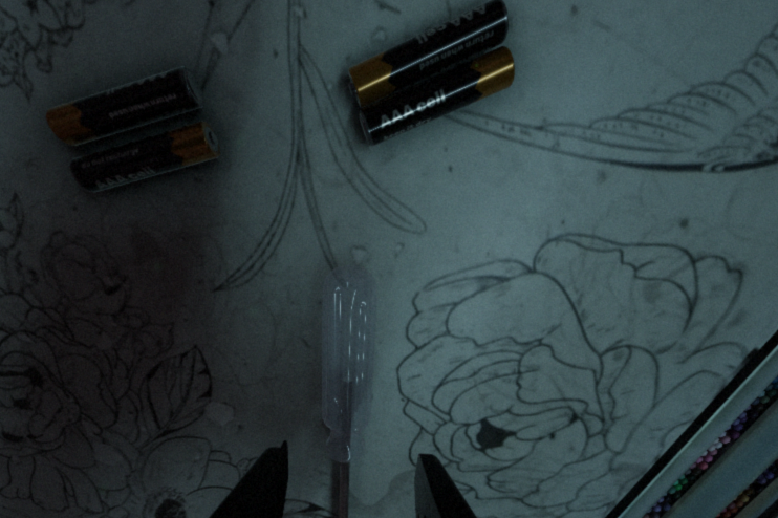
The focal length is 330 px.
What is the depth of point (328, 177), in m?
0.11
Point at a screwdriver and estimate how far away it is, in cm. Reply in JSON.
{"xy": [343, 376], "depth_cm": 11.2}
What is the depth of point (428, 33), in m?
0.09
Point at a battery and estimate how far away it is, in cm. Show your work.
Position in the image: (463, 30)
Endpoints: (350, 90), (508, 16)
Size in the image = √((508 - 350)² + (90 - 16)²) = 174 px
Actual size ≈ 4.4 cm
Depth = focal length · actual size / size in the image = 330 · 4.4 / 174 = 8.3 cm
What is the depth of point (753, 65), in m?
0.10
